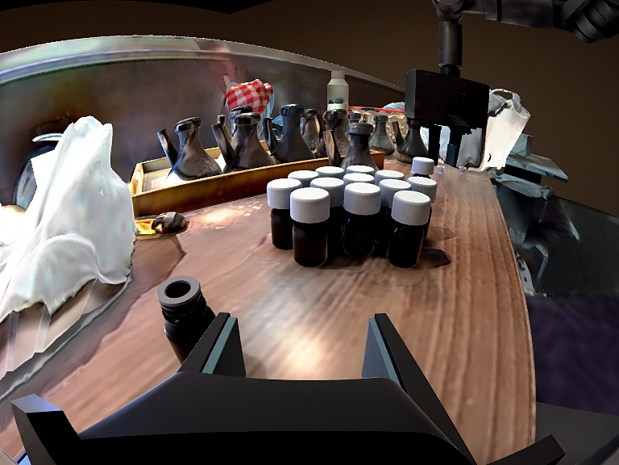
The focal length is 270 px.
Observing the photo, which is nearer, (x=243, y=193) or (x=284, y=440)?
(x=284, y=440)

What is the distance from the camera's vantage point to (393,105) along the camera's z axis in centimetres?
94.4

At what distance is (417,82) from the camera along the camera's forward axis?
1.191 ft

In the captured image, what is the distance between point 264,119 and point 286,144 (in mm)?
54

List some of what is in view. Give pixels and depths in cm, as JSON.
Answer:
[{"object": "dark ceramic pot", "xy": [189, 166], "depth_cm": 31.6}, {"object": "capped small dark bottle", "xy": [405, 237], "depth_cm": 18.0}]

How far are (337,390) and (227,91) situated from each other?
673mm

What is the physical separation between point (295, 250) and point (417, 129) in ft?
1.389

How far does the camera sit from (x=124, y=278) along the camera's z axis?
16.7 cm

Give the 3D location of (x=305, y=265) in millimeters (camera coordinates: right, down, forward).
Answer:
(-3, 23, 193)

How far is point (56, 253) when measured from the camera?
10.7cm

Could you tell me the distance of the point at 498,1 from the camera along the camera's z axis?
231 mm

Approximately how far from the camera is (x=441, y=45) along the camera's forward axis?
34.6 centimetres

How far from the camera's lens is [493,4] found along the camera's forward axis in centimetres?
23.5

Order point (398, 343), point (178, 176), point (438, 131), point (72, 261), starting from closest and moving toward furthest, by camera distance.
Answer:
1. point (398, 343)
2. point (72, 261)
3. point (178, 176)
4. point (438, 131)

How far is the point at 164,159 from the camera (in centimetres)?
45.8

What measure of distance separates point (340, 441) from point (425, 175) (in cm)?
31.8

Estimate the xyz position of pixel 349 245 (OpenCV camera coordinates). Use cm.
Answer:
(3.0, 1.0, 20.5)
